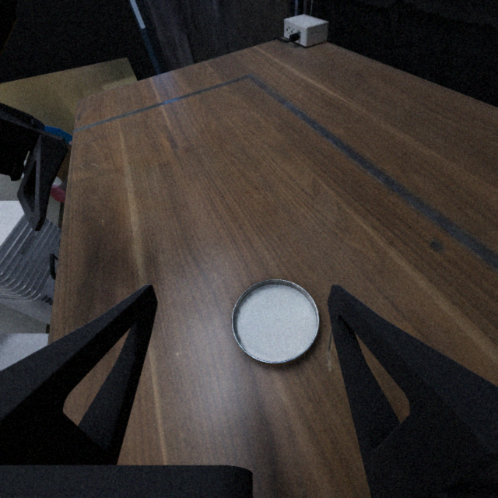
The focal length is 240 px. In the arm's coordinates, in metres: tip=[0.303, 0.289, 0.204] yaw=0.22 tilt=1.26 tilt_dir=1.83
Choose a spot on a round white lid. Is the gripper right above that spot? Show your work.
Round white lid: pixel (265, 332)
Where the gripper would land: (264, 353)
Error right in the picture: about 0.002 m
Error up in the picture: about 0.019 m
Picture right, in the arm's axes = (cos(yaw), sin(yaw)) = (cos(0.22), sin(0.22)) = (0.976, 0.218)
Picture up, in the arm's axes = (-sin(yaw), cos(yaw)) = (-0.218, 0.976)
Move = error right * picture right + error up * picture up = 0.002 * (0.976, 0.218) + 0.019 * (-0.218, 0.976) = (-0.002, 0.019) m
New position = tip + move = (0.303, 0.289) + (-0.002, 0.019) = (0.301, 0.308) m
Length of the move = sqrt((-0.002)^2 + 0.019^2) = 0.019 m
Lined up (within 0.02 m)? 0.019 < 0.02, so yes
